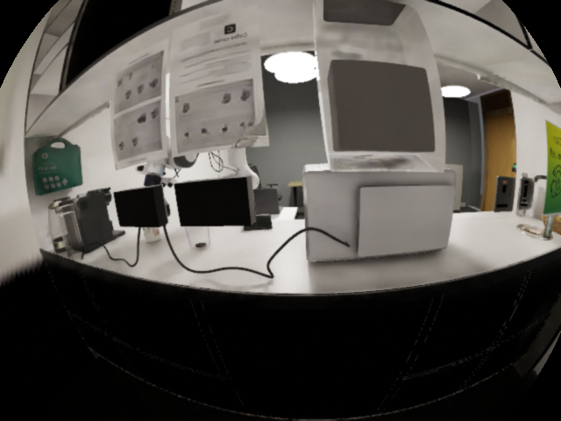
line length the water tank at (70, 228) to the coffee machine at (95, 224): 135 millimeters.
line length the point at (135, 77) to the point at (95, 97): 509 millimeters.
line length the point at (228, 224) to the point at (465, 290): 595 millimeters.
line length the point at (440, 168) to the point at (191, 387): 1135 millimeters.
